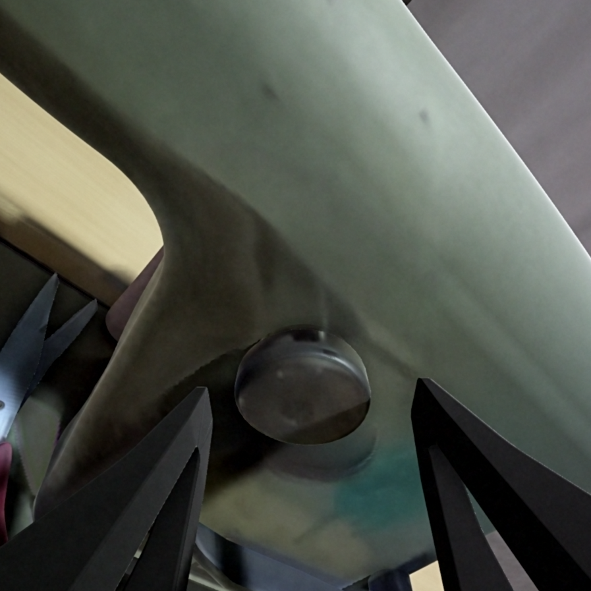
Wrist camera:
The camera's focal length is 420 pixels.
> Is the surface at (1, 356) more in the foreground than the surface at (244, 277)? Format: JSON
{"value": false}
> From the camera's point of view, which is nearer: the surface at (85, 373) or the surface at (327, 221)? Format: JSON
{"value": "surface at (327, 221)"}
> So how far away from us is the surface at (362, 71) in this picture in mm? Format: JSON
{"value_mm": 88}
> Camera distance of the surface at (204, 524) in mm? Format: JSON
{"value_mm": 166}
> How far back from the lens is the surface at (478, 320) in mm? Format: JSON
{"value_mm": 115}
